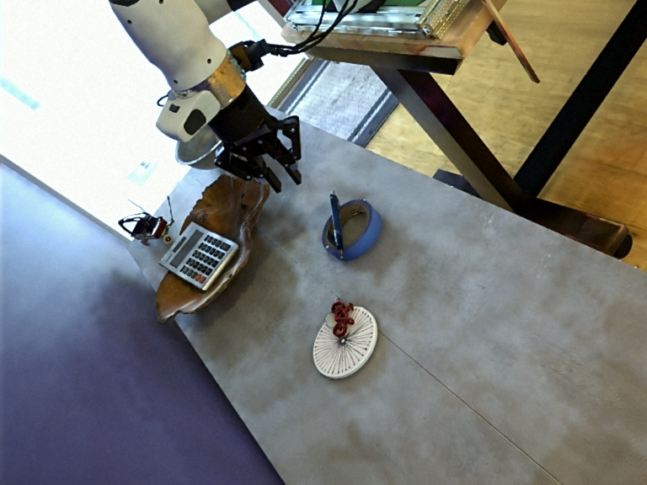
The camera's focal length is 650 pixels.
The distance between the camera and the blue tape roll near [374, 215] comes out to 949 mm.
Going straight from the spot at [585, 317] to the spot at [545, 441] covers 137 mm.
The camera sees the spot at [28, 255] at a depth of 985 mm.
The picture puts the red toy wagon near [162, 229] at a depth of 1341 mm.
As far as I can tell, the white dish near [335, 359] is 863 mm from the camera.
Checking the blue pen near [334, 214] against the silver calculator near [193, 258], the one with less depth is the blue pen.
